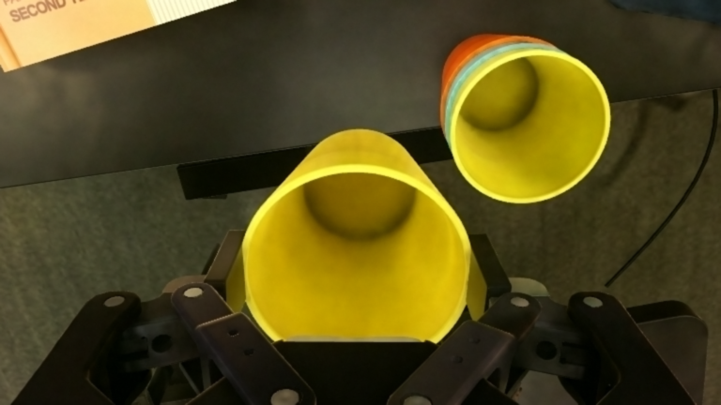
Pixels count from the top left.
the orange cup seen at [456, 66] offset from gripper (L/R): 5.3 cm right
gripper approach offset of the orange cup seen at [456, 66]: 13.1 cm
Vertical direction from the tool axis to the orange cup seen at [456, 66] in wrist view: up
